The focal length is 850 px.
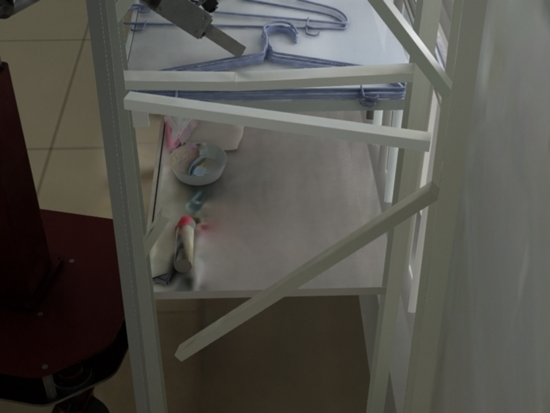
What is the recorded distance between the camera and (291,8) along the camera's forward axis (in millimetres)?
1641

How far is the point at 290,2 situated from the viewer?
1664 mm

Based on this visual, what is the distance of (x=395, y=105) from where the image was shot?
1.389 meters

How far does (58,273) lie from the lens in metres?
1.970

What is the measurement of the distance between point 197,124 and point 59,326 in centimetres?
54.5

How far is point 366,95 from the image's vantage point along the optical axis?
4.532 feet

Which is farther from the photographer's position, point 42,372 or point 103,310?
point 103,310

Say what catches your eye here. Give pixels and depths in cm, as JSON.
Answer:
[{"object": "tube", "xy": [183, 251], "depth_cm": 167.0}, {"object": "lilac hanger", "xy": [296, 59], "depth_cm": 146.2}]

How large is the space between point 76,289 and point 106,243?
0.532 feet

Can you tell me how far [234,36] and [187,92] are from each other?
230 millimetres

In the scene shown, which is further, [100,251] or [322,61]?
[100,251]

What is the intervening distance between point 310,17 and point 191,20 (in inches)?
13.73

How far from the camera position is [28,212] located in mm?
1824

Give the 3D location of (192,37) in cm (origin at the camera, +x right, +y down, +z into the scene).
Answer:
(-15.1, -30.9, 155.0)

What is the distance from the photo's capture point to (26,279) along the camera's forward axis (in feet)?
6.093

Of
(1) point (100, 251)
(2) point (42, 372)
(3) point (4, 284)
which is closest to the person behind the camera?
(2) point (42, 372)

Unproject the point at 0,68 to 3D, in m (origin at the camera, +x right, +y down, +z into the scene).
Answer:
(-0.531, -0.268, 1.642)

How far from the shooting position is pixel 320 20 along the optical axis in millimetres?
1585
